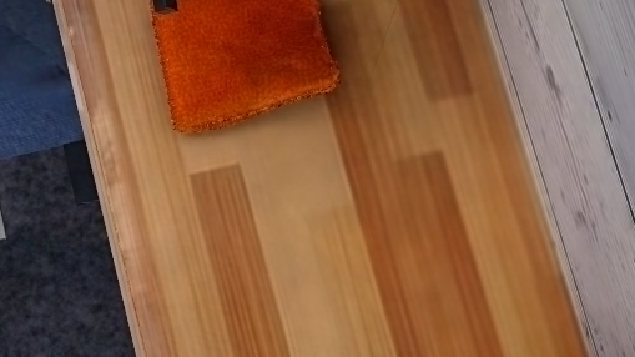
Q1. Report the depth value at the point at x=252, y=70. Use cm. Number only.
A1. 63.0

Q2. Say the depth of the point at x=233, y=119. Use cm. Number only.
A2. 63.0

Q3. Please report the distance between the lens and the point at x=59, y=272. Use cm. Number only.
A3. 113.4

Q4. What's the camera depth reading for the point at x=48, y=297? Use cm. Number only.
A4. 112.7

Q5. What's the range from the camera to the point at x=280, y=25? Use cm. Number only.
A5. 64.2

